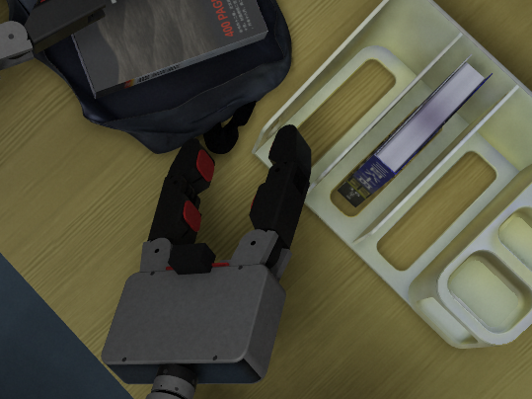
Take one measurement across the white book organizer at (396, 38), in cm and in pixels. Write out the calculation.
Real span ~ 29.9 cm
Opposite edges: (366, 262), (529, 90)
Span in the image = sqrt((529 - 366)**2 + (262 - 90)**2) = 237 px
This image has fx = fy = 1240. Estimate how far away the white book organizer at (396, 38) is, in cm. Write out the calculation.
Depth = focal length * real span / span in the image = 1240 * 29.9 / 237 = 156.4 cm
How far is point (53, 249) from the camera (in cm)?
157.3
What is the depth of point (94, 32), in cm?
159.3
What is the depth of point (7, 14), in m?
1.639
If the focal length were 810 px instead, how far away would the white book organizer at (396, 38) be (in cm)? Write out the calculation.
Depth = focal length * real span / span in the image = 810 * 29.9 / 237 = 102.2 cm
